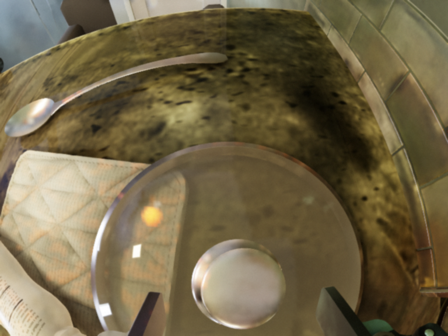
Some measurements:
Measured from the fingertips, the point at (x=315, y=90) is 20 cm away.
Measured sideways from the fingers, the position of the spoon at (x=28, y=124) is 25 cm left.
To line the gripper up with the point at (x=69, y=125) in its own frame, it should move 17 cm left and 10 cm up.
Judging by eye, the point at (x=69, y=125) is 19 cm from the camera.
